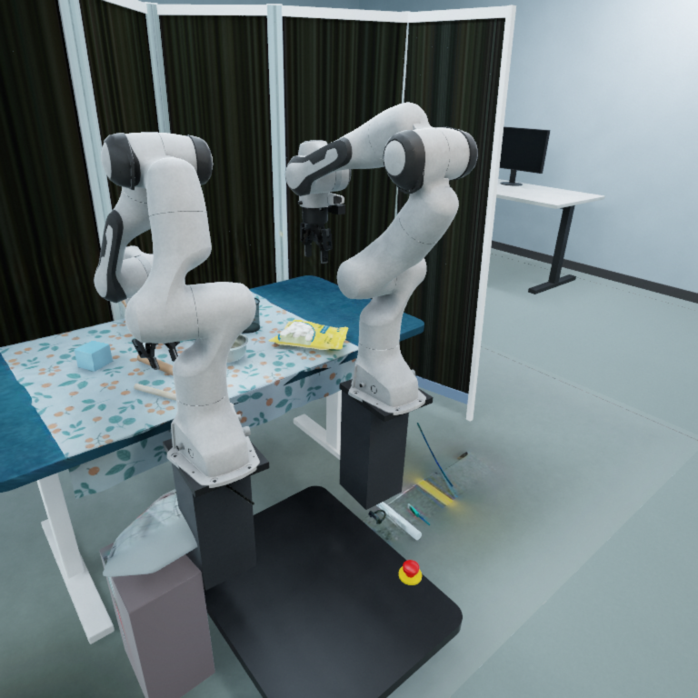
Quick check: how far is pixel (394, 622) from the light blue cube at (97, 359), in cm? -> 113 cm
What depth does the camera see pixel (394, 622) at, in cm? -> 145 cm
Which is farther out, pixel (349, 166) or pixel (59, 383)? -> pixel (59, 383)
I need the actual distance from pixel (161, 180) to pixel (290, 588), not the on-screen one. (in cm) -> 118 cm
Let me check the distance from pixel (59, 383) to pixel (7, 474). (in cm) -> 39 cm
